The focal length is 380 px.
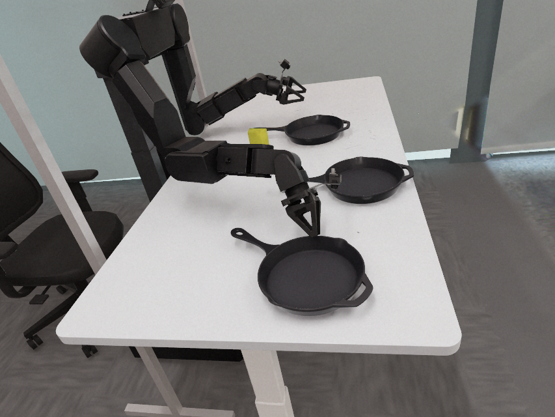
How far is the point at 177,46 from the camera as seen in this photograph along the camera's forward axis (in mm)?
1351

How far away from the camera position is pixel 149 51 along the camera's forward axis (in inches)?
44.07

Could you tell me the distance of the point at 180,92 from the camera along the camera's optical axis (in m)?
1.45

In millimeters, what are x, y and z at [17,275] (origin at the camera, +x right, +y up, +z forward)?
(-1078, -280, 1563)

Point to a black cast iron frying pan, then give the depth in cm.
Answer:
(298, 262), 85.2 cm

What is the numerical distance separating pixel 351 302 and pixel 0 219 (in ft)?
5.76

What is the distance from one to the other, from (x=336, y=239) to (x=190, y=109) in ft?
3.09

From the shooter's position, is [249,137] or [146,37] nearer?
[146,37]

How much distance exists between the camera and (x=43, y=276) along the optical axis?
1.54m

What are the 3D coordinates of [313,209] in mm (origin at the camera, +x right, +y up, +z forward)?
(79, -2, 834)

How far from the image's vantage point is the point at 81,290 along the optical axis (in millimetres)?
1888

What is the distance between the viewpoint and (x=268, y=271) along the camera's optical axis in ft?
2.72

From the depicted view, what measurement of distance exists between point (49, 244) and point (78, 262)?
0.25 metres

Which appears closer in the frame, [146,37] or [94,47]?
[94,47]

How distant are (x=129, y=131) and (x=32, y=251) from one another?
2.793ft

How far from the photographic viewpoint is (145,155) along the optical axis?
53.07 inches

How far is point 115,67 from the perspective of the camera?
989 millimetres

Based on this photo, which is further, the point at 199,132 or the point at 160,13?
the point at 199,132
